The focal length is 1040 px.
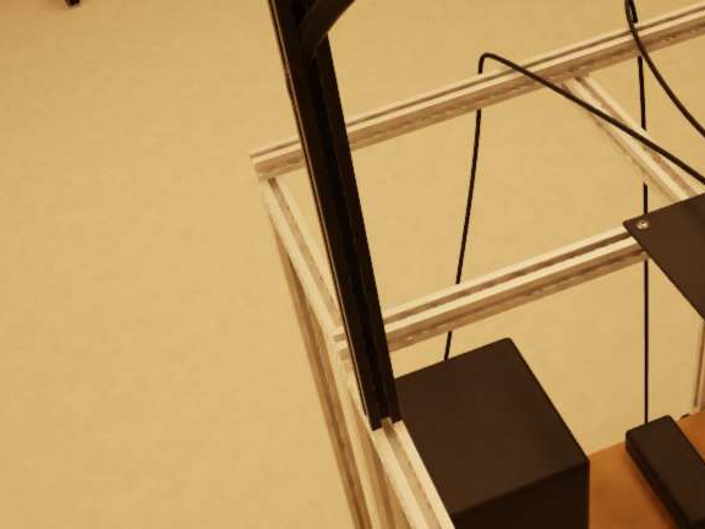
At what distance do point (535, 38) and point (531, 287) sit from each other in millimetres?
1463

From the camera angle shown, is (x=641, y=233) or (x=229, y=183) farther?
(x=229, y=183)

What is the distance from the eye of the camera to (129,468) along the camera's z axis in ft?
4.701

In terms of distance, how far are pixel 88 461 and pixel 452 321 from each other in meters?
0.915

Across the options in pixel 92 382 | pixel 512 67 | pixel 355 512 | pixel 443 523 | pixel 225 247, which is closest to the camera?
pixel 443 523

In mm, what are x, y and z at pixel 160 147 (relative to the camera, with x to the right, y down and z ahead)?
(-363, -222, 1974)

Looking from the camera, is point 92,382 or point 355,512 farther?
point 92,382

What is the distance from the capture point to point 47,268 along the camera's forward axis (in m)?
1.767

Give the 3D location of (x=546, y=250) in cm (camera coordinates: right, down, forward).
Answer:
(30.2, -2.2, 161.6)

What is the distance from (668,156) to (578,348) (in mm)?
778

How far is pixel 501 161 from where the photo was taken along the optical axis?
1.790 metres

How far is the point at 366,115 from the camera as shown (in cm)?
83.7

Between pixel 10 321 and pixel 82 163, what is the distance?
0.407m

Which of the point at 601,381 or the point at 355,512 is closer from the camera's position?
the point at 355,512

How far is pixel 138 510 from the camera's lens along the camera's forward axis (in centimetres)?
138.0

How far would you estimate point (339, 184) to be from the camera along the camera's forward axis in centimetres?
51.3

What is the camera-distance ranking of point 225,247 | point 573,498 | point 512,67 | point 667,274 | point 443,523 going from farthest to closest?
1. point 225,247
2. point 573,498
3. point 512,67
4. point 667,274
5. point 443,523

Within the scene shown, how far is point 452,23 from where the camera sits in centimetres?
213.4

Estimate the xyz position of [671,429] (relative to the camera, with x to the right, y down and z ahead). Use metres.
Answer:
(0.367, 0.190, 1.196)

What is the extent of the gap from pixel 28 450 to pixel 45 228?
497 mm

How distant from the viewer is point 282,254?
88.2 cm

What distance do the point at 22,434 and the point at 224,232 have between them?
47.4 centimetres

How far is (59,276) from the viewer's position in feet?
5.736
